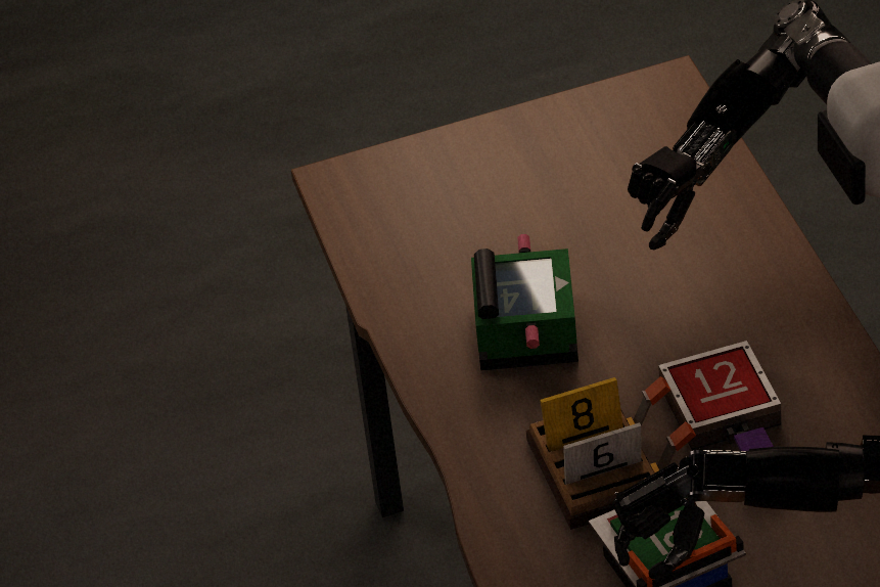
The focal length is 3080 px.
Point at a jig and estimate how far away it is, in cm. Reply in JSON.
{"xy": [751, 435], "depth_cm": 430.0}
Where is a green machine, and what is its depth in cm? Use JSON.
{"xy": [524, 315], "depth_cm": 446.0}
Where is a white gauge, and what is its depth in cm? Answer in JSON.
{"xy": [628, 451], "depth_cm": 428.6}
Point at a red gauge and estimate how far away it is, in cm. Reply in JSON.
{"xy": [729, 381], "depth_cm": 440.6}
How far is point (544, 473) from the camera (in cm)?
435.2
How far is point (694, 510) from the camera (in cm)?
401.4
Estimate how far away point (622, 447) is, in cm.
427.4
